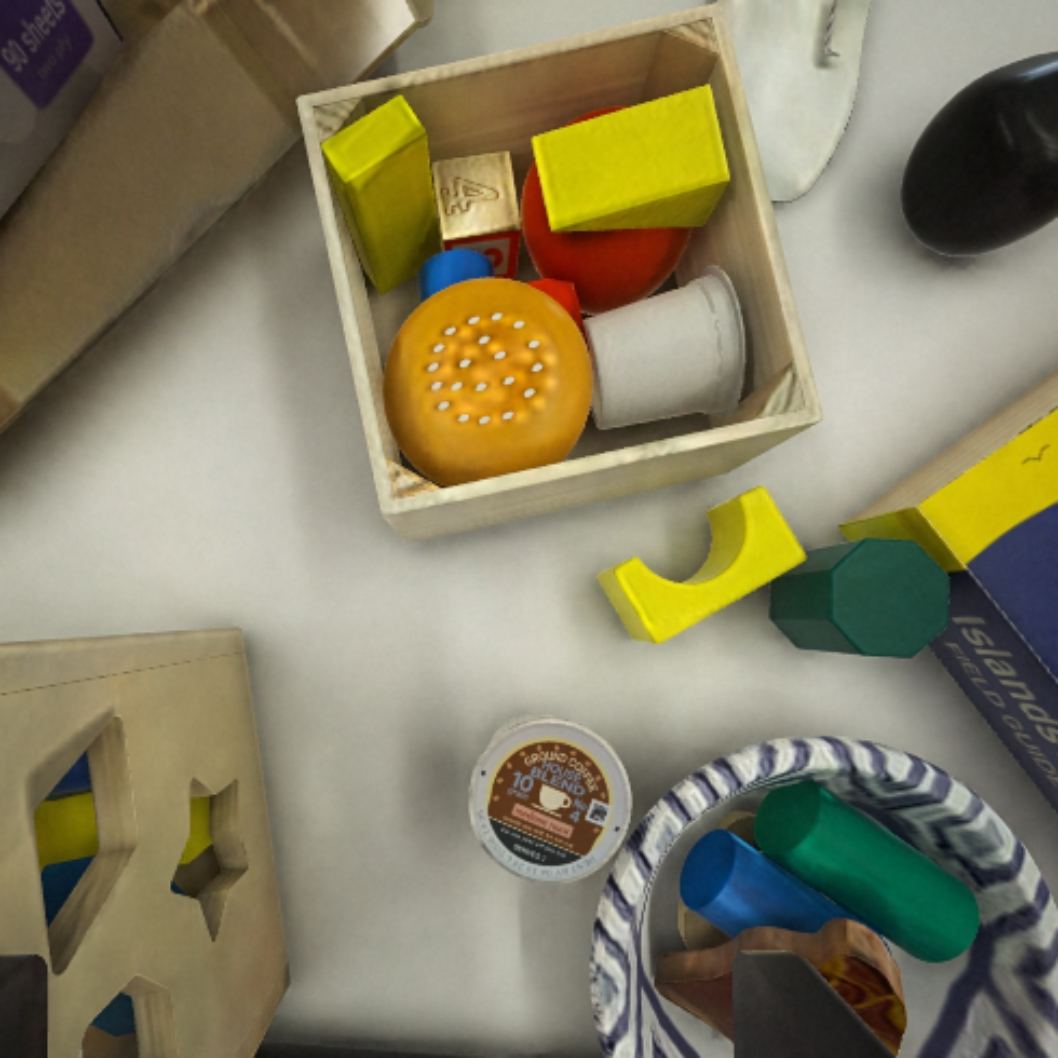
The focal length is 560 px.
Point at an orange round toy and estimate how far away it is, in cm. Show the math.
Location: (473, 396)
Opposite edges: (382, 400), (589, 354)
Apparent size = √((589 − 382)² + (400 − 354)²) = 212 px
Actual size ≈ 6.9 cm
Depth = focal length × actual size ÷ apparent size = 560 × 6.9 ÷ 212 = 18.2 cm
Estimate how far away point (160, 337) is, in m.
0.230
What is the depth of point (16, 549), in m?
0.227
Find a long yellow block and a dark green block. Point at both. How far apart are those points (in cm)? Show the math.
Long yellow block: at (629, 188), depth ≈ 16.9 cm
Dark green block: at (812, 612), depth ≈ 18.8 cm
Offset in the image plane ≈ 14.6 cm
Depth offset = 18.8 − 16.9 = 1.9 cm
Total distance = √(offset in the image plane² + depth offset²) = √(14.6² + 1.9²) = 14.7 cm
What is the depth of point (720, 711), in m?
0.217
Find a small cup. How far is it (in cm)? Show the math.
Location: (547, 821)
Opposite edges: (476, 764), (623, 838)
Apparent size = √((623 − 476)² + (838 − 764)²) = 165 px
Actual size ≈ 5.0 cm
Depth = focal length × actual size ÷ apparent size = 560 × 5.0 ÷ 165 = 17.0 cm
